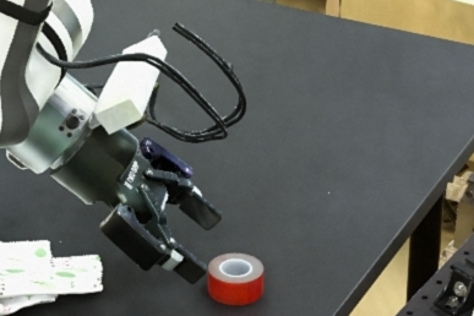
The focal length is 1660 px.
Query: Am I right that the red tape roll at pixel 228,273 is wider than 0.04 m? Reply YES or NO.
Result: YES
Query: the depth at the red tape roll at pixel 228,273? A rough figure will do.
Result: 1.6 m
